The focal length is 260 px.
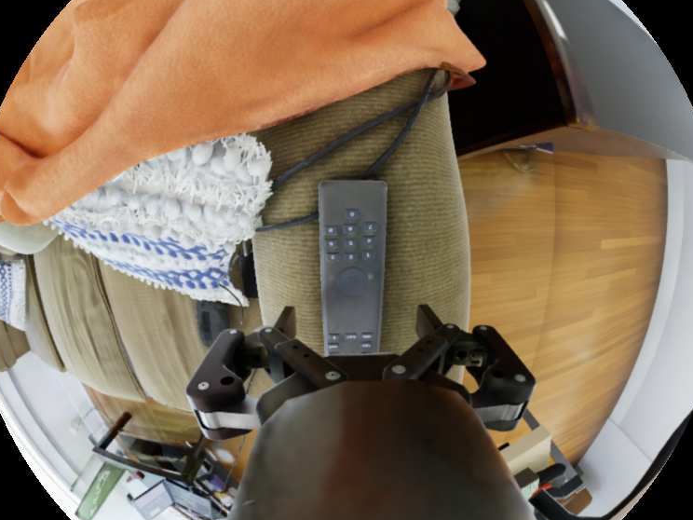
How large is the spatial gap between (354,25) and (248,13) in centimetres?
10.2

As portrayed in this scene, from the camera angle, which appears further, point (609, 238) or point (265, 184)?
point (609, 238)

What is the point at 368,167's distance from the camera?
0.577ft

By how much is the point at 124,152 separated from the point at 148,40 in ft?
0.20

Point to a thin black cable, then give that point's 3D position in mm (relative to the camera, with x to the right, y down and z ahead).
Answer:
[382,161], at (24, -66, 166)

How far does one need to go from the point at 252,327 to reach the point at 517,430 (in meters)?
1.81

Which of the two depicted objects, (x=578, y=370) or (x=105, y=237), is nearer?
(x=105, y=237)

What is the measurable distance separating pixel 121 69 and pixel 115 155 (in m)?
0.05

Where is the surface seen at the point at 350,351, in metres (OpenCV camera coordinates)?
(0.003, 0.074, 0.201)

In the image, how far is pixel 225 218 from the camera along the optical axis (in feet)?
0.59

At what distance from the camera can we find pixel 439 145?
193mm

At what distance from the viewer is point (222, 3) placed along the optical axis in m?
0.06

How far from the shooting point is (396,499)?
27 mm

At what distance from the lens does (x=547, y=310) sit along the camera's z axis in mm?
1018

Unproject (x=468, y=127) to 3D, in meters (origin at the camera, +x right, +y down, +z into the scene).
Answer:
(0.351, -0.380, 0.624)

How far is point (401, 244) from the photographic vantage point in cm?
19.4

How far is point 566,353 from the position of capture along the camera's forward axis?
3.577 feet

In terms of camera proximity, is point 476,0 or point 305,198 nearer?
point 305,198
